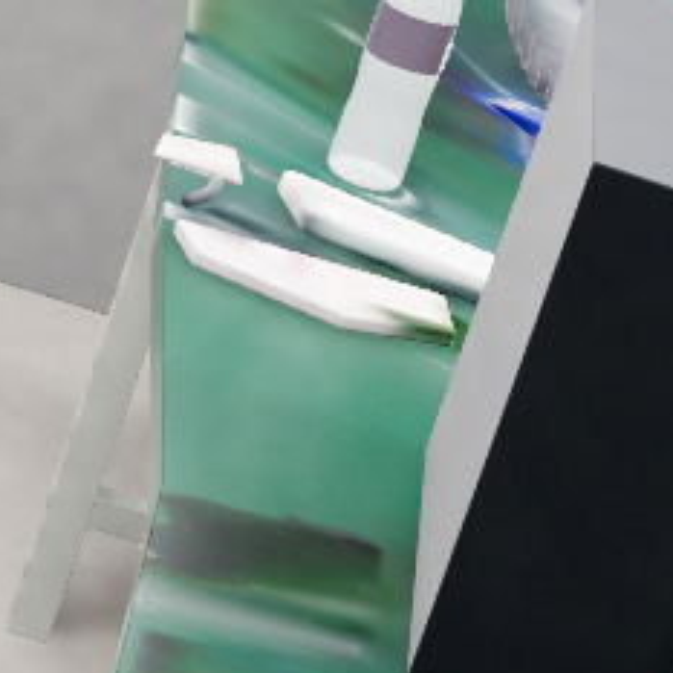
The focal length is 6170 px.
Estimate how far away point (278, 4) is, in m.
5.09
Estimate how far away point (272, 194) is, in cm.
464.1
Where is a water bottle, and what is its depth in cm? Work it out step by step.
Location: (420, 38)
Edge pixels: (358, 76), (429, 100)
Size in pixels = sqrt((429 - 358)^2 + (100 - 76)^2) = 75 px
Real size: about 5.7 cm
Distance from the camera = focal length * real size / size in pixels = 6170 * 5.7 / 75 = 468.9 cm
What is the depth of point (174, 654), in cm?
378.0
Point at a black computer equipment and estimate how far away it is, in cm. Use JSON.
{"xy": [657, 330], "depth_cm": 378.0}
